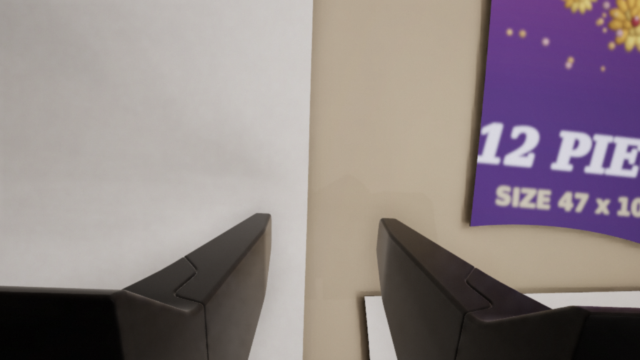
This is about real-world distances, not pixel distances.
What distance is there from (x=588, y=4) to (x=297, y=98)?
0.342 ft

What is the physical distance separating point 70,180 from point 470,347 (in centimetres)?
11.8

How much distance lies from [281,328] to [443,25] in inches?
4.39

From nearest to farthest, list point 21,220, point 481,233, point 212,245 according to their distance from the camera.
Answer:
point 212,245 < point 21,220 < point 481,233

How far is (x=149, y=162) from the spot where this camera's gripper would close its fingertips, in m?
0.058

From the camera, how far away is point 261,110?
0.435ft

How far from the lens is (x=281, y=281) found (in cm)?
13.5

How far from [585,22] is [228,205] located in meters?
0.134

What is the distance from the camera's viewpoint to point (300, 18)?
133mm

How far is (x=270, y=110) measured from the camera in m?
0.133

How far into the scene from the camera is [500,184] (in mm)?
143

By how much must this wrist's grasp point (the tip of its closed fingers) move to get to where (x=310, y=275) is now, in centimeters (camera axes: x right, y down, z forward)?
(-0.4, 1.6, 2.4)

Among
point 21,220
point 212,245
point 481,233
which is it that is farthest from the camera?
point 481,233

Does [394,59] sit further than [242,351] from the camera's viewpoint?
Yes

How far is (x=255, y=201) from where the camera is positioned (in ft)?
0.438

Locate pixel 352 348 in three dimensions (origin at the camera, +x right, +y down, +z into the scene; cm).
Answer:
(1.1, 5.6, 14.1)

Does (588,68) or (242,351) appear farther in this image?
(588,68)

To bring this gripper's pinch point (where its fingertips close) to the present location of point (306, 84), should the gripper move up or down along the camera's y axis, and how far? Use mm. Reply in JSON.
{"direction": "up", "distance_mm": 45}

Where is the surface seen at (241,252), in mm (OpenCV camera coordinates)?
(-15, 14, 83)

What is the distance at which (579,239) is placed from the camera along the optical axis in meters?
0.150

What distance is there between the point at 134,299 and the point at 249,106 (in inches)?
3.79

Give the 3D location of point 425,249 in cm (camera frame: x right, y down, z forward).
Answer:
(2.2, 1.4, 8.8)

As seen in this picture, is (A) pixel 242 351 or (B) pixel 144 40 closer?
(A) pixel 242 351

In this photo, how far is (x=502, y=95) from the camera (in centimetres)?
14.2

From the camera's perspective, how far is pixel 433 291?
2.90 inches

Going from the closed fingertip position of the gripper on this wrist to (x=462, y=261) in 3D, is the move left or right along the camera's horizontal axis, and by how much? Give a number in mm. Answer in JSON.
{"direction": "right", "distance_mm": 26}

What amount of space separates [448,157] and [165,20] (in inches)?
3.89
